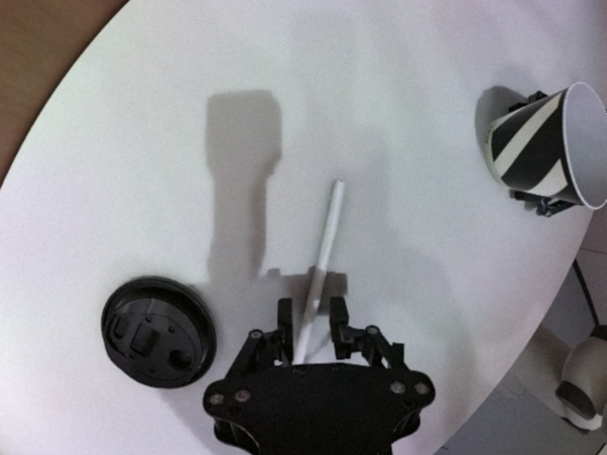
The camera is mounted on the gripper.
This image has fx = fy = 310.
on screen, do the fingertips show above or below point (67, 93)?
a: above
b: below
b: below
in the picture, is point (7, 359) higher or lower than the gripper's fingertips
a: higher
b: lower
b: lower
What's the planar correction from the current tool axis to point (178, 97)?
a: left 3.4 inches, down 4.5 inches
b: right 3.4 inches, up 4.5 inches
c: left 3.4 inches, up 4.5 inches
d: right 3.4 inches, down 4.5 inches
c: left 3.4 inches, up 4.5 inches
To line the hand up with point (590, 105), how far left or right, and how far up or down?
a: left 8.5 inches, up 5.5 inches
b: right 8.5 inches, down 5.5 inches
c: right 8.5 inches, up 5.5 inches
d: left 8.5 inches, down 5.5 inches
c: right 8.5 inches, up 5.5 inches
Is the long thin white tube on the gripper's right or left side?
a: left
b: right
b: right
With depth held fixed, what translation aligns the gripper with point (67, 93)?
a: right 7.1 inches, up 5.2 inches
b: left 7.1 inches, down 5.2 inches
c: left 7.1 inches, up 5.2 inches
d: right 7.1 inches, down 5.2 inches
c: left 7.1 inches, up 5.2 inches
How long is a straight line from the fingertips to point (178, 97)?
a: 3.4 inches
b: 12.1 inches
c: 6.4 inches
c: 6.4 inches
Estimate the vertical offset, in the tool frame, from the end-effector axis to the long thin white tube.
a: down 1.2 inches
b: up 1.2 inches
b: up 1.2 inches
